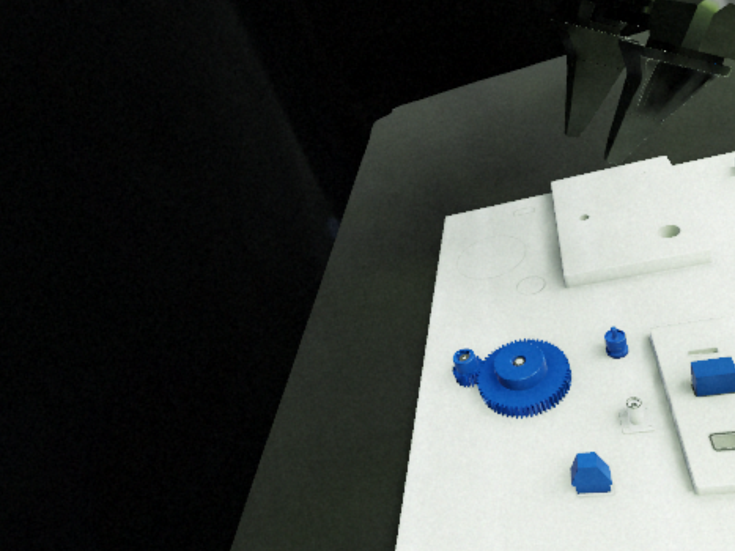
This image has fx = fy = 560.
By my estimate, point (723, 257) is 386 mm from the camera.
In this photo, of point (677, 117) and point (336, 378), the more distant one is point (677, 117).
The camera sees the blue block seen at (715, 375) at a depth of 288 mm.
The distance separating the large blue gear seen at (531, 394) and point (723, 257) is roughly 183 mm.
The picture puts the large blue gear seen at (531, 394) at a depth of 345 mm.
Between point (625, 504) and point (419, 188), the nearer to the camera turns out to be point (625, 504).
